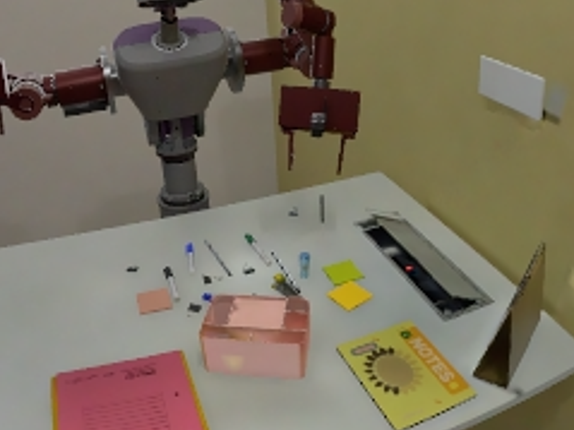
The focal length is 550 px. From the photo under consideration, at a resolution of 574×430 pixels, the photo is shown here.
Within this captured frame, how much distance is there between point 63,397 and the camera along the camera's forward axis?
93.7 cm

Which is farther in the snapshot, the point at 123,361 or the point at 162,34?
the point at 162,34

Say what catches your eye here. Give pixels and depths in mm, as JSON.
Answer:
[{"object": "pink organizer", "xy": [231, 325], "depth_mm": 1008}, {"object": "yellow notebook", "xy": [392, 373], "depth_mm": 1000}, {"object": "desk calendar", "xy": [505, 339], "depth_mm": 1059}]

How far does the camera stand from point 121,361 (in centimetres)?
103.1

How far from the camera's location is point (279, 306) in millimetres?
1067

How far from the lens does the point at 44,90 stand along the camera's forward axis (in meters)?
1.212

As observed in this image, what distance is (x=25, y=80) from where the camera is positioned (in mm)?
1199

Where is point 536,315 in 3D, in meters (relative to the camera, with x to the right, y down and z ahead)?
(0.524, 0.218, 1.059)

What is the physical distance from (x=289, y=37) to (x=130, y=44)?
0.447 meters

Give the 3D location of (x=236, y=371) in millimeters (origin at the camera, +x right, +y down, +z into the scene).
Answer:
(-90, 299, 1017)

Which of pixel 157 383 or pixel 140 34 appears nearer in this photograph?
pixel 157 383

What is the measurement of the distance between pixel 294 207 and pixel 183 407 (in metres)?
0.761

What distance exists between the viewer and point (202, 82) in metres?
1.311

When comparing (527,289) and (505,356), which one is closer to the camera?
(527,289)

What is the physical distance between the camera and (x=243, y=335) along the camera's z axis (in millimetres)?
1018

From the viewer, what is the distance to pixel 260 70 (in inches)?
55.15

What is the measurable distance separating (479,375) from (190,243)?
78.0cm

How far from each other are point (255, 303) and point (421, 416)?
1.278 ft
